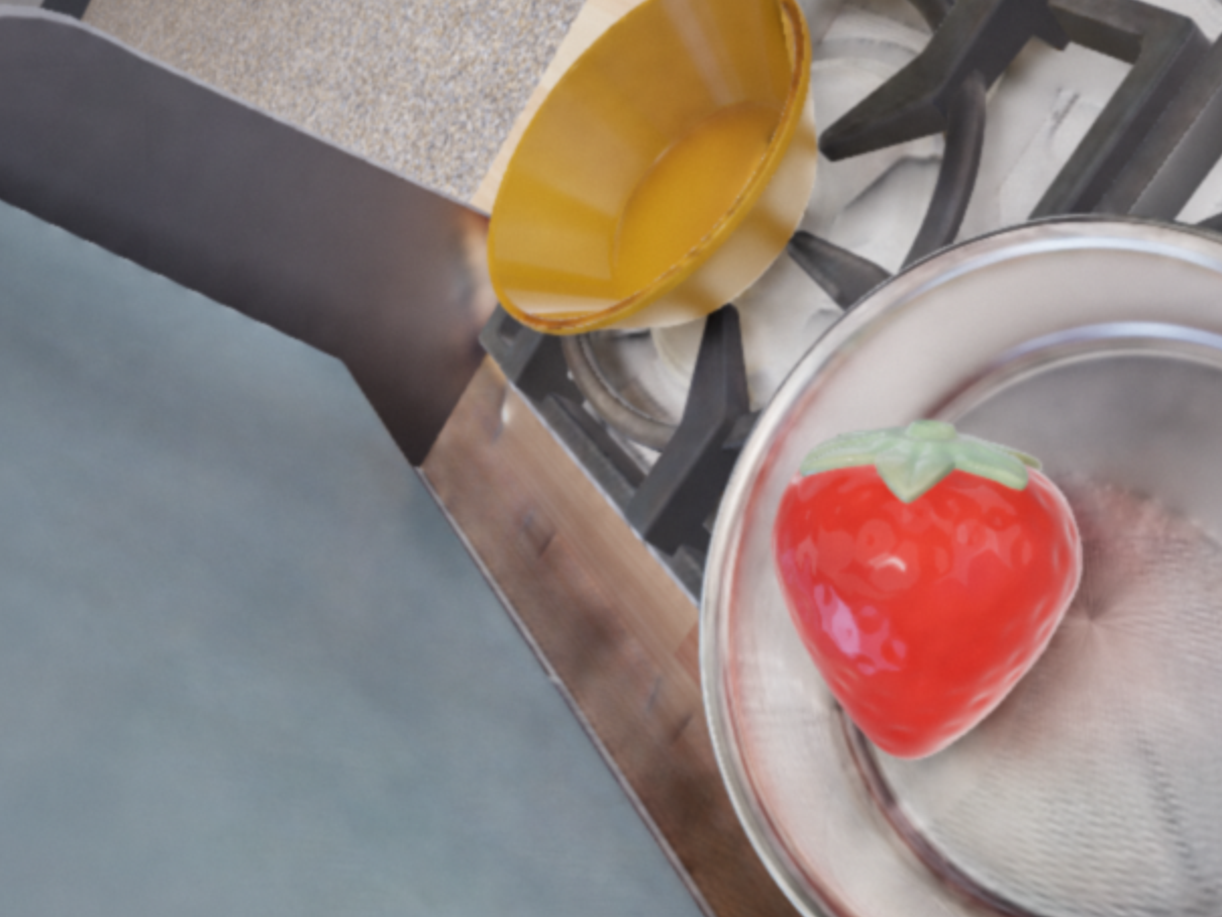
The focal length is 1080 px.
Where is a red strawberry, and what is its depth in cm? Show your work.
Position in the image: (885, 608)
Edges: (838, 435), (1011, 687)
Span in the image = sqrt((1011 - 838)^2 + (687 - 435)^2) = 306 px
Physical span: about 3.9 cm
Depth = focal length * physical span / span in the image = 1080 * 3.9 / 306 = 13.8 cm
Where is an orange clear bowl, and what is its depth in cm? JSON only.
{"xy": [701, 73], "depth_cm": 23.2}
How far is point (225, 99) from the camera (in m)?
0.254
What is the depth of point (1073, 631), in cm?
15.3
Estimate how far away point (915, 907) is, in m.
0.145
